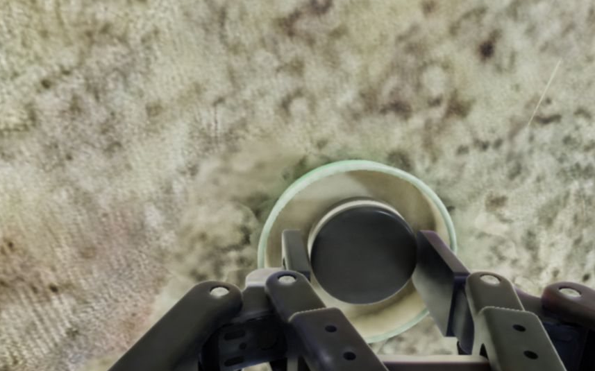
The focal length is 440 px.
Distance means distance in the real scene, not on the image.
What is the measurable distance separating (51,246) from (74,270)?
0.013 meters

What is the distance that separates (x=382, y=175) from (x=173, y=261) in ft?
0.297

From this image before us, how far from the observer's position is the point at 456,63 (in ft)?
0.528

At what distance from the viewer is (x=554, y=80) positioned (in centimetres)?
16.5

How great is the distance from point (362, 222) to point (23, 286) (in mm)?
140

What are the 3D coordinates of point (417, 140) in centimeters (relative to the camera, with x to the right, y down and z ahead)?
(4.5, -1.7, 16.8)

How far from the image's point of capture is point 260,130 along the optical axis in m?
0.164

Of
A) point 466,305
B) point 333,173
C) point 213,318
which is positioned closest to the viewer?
point 213,318

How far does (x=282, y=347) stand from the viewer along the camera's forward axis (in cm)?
11.8

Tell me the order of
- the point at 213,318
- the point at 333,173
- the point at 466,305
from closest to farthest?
the point at 213,318 < the point at 466,305 < the point at 333,173

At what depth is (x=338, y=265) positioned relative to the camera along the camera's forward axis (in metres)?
0.162

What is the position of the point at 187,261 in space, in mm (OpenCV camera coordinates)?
(-45, 31, 178)

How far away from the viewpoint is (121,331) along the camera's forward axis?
0.608ft

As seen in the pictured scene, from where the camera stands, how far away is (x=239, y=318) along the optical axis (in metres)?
0.111

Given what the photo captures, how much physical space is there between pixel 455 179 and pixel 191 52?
0.363ft

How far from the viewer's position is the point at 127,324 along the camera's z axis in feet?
0.606

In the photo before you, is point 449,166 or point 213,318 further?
point 449,166

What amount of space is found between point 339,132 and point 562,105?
8.4 cm

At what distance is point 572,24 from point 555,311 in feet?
0.344

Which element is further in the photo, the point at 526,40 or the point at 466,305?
the point at 526,40

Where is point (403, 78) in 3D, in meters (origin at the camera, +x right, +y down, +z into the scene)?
(0.038, -0.039, 0.161)

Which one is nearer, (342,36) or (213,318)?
(213,318)

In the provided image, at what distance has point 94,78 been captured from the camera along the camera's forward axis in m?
0.155
